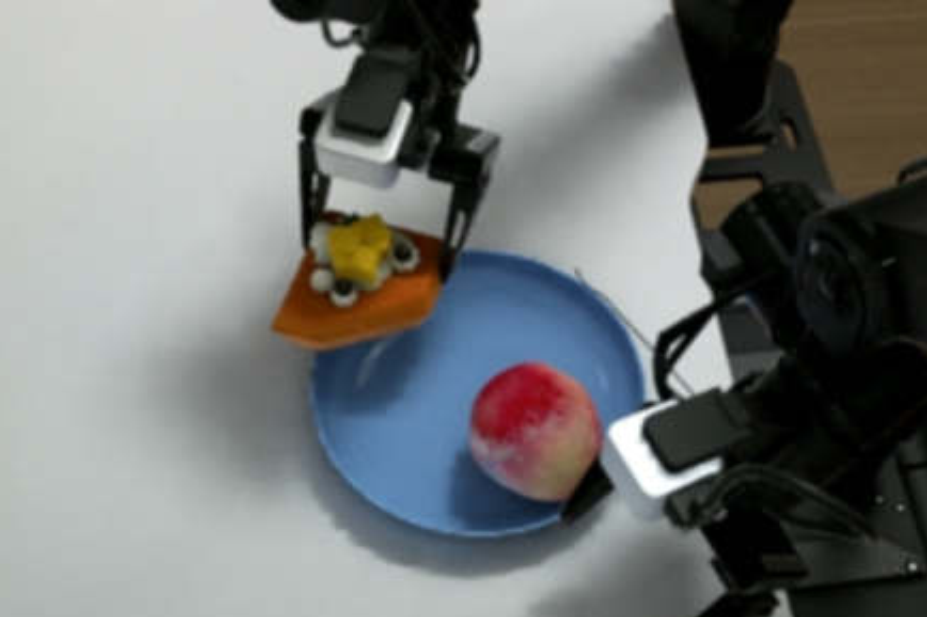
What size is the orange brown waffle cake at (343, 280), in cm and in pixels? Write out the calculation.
Physical size ≈ 7.8 cm
Edges: (300, 262), (424, 315)
Size in the image = √((424 - 300)² + (315 - 262)²) = 135 px
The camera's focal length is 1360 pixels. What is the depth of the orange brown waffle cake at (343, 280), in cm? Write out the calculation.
Distance = focal length · physical size / size in the image = 1360 · 7.8 / 135 = 78.6 cm
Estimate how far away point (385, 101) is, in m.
0.674
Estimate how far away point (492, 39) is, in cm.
99.5
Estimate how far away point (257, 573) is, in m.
0.767
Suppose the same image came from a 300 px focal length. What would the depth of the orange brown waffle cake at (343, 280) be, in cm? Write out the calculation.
Distance = focal length · physical size / size in the image = 300 · 7.8 / 135 = 17.3 cm
